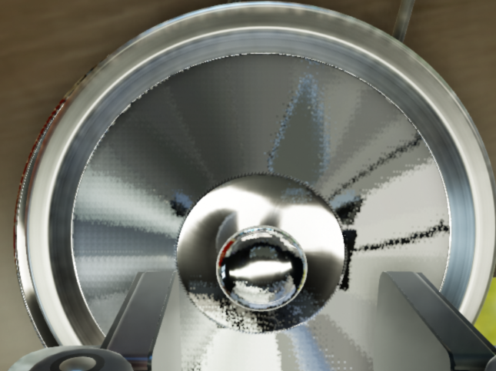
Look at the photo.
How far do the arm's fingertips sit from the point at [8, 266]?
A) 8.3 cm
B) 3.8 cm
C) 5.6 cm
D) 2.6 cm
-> A
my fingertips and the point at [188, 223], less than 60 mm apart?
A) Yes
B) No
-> A
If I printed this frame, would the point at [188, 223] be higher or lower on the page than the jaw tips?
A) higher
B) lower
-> A
